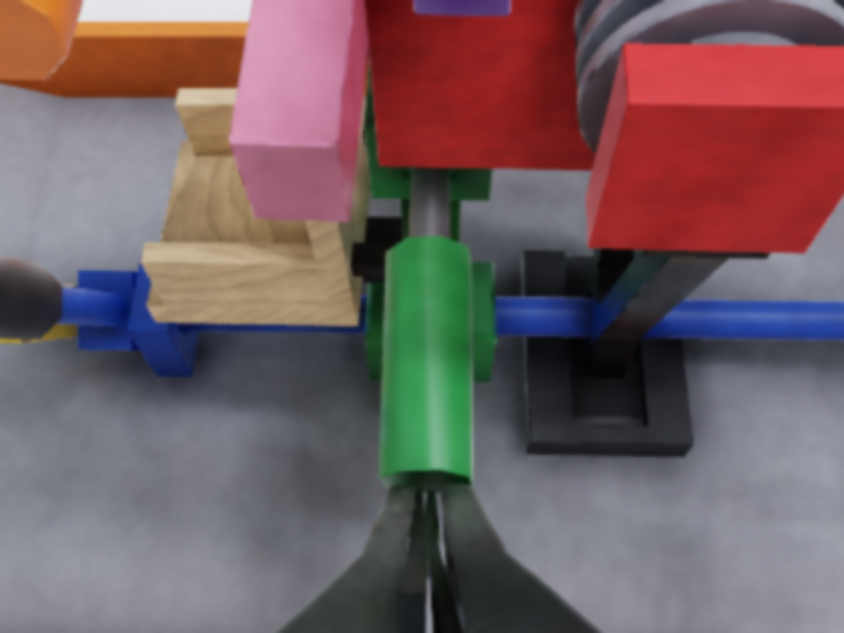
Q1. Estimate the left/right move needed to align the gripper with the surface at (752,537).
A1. 83 millimeters right

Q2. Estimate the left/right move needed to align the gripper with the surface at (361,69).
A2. 9 millimeters left

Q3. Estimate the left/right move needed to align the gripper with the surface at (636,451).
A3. 56 millimeters right

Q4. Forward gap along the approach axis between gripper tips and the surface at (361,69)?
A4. 25 millimeters

